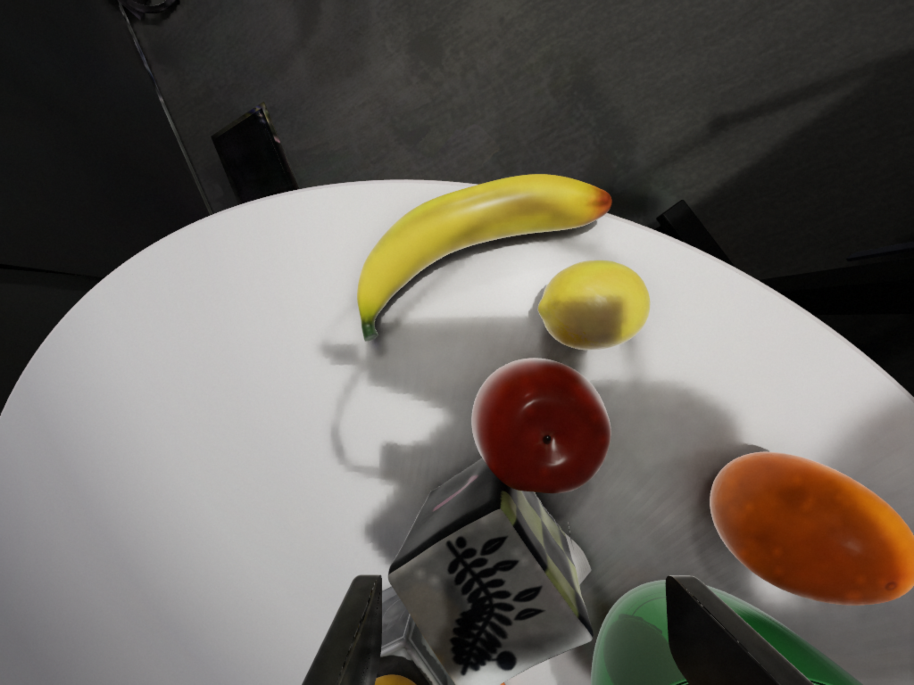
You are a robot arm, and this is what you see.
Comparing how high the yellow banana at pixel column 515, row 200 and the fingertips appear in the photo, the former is higher.
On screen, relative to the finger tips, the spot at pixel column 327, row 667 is lower.
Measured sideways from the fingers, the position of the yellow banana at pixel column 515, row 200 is 0.7 inches right.
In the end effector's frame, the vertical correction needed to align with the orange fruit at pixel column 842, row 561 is 0.9 inches down.
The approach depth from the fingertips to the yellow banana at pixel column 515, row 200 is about 2.9 inches.
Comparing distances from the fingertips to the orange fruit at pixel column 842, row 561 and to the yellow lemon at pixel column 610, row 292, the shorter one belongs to the yellow lemon.
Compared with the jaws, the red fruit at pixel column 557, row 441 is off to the right.
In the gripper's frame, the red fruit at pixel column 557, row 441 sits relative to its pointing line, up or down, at 1.0 inches up.
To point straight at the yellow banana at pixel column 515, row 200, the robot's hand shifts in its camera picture up.
